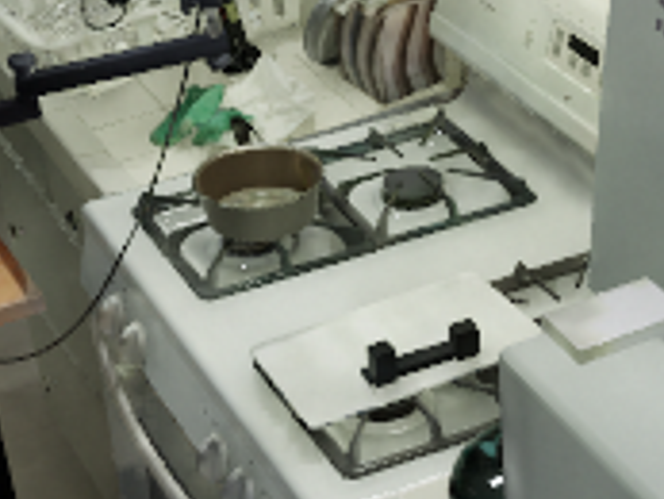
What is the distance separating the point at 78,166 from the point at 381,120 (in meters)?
0.415

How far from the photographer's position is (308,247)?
251.6 cm

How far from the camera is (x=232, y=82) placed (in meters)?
2.859

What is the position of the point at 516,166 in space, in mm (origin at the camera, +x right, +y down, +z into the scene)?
(239, -107, 2605)

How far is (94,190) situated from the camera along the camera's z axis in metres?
2.654

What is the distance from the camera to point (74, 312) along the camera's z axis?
3.112m

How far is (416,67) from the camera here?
9.029 feet

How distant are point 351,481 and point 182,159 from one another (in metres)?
0.753

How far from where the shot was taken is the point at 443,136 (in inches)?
106.24

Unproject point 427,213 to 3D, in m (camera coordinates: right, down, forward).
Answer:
(0.122, -0.046, 2.559)

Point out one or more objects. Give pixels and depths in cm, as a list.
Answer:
- burner grate (174, 239): 247.0 cm
- stove grate (489, 174): 253.1 cm
- brown pot (247, 182): 253.7 cm

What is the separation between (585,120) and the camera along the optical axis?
7.798 ft

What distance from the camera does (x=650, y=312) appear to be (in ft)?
3.162
